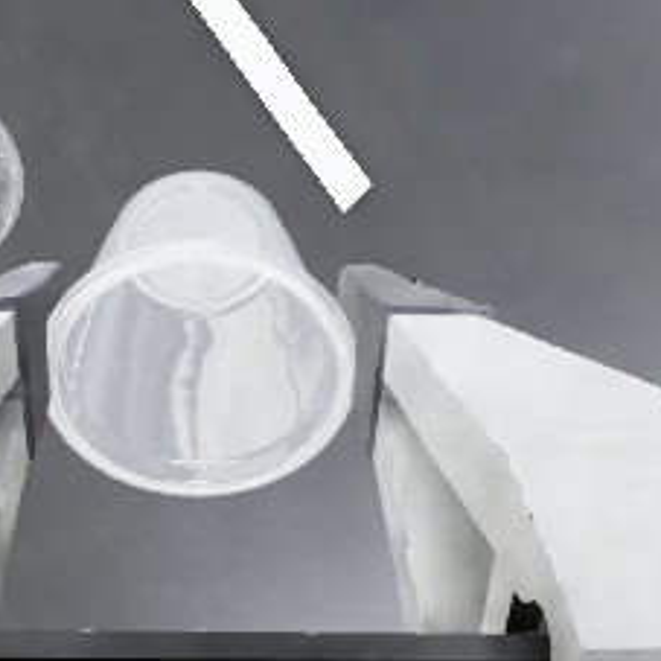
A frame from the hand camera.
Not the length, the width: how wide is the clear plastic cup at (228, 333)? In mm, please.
~42 mm

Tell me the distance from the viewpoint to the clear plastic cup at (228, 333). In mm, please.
~190 mm

